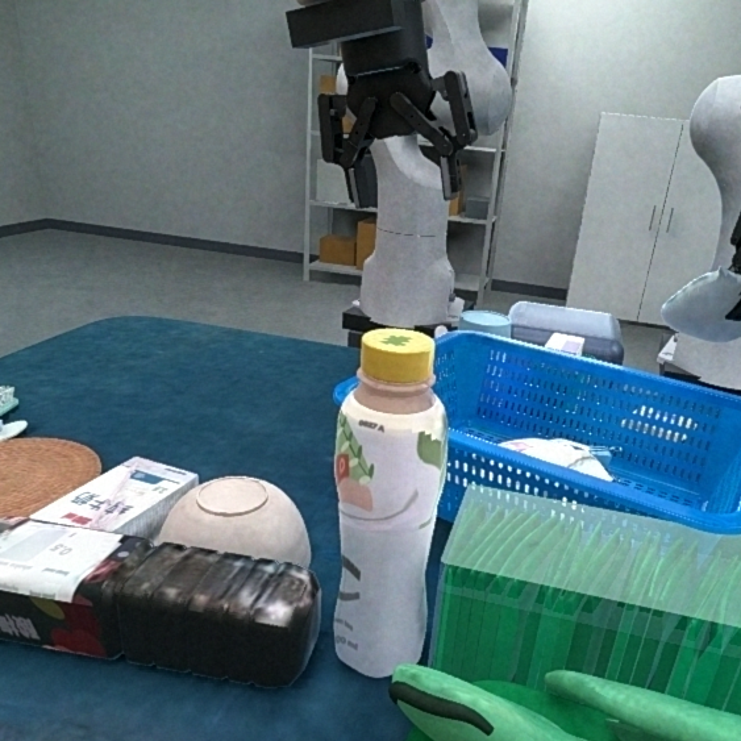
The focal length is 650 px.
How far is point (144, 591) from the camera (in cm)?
38.4
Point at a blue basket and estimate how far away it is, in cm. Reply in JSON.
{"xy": [728, 477], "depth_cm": 60.0}
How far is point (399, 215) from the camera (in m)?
0.972
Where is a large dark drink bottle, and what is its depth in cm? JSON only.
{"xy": [87, 607], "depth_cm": 38.6}
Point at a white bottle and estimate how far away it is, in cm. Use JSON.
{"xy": [391, 470], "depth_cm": 34.6}
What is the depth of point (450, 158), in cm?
58.7
